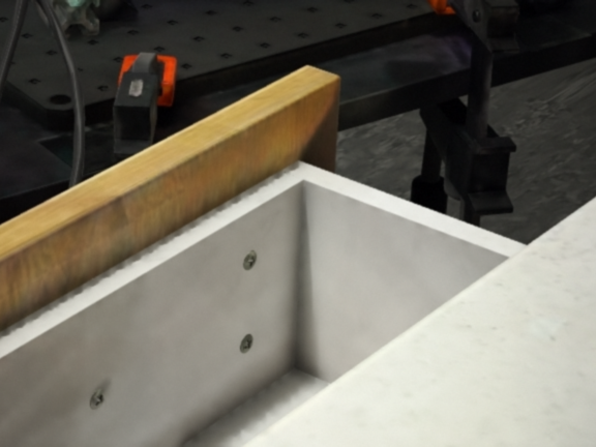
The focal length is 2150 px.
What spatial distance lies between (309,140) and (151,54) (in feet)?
0.629

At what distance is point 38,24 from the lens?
3.813ft

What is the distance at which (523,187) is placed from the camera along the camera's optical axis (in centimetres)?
267.0

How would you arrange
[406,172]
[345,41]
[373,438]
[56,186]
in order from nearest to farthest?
[373,438]
[56,186]
[345,41]
[406,172]

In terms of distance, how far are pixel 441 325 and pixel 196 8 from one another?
54.5cm

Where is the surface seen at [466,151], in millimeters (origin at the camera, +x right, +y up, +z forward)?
(92, 39, 1178)

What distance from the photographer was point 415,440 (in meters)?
0.619

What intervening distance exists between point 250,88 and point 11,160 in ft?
0.488

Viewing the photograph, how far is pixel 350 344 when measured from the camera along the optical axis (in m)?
0.925

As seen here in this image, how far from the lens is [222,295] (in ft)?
2.897

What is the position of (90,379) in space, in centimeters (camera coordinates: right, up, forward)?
(-7.9, -6.0, 82.4)

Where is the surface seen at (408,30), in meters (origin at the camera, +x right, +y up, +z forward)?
(0.061, 0.107, 1.195)

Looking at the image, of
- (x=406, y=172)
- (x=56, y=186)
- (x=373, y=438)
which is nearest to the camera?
(x=373, y=438)

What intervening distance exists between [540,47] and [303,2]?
13.4 cm

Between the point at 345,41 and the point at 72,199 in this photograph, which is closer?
the point at 72,199

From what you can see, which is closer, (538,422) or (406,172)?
(538,422)

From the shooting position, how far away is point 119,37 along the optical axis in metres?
1.151

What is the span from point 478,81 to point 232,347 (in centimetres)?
31.5

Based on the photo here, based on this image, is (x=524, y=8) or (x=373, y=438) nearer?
(x=373, y=438)

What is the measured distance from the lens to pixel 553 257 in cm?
71.8

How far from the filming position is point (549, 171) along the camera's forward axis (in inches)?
106.81

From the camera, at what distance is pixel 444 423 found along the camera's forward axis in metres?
0.627

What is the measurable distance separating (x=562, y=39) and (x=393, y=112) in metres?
0.121
